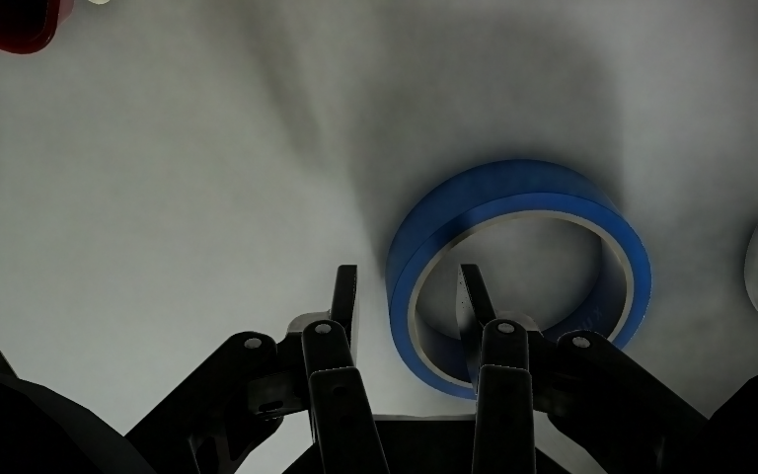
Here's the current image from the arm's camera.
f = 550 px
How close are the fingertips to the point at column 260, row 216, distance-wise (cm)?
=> 6.0 centimetres
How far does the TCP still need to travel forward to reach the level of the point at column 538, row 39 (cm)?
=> 1.3 centimetres
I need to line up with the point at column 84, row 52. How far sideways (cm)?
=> left 10.1 centimetres
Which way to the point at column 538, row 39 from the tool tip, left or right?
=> right
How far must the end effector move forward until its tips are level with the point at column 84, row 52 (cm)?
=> 1.0 centimetres
